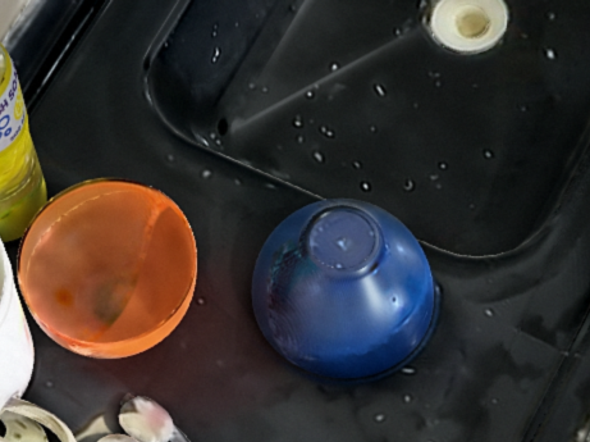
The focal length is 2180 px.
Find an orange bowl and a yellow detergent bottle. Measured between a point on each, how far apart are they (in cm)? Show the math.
Orange bowl: at (114, 264), depth ≈ 147.6 cm
Yellow detergent bottle: at (1, 174), depth ≈ 142.0 cm
Offset in the image plane ≈ 9.2 cm
Depth offset = 147.6 − 142.0 = 5.6 cm
Total distance = √(offset in the image plane² + depth offset²) = √(9.2² + 5.6²) = 10.8 cm
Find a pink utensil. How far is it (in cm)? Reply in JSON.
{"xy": [152, 432], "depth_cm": 140.9}
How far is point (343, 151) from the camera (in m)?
1.63
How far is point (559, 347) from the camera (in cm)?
143.6
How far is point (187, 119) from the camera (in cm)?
159.6
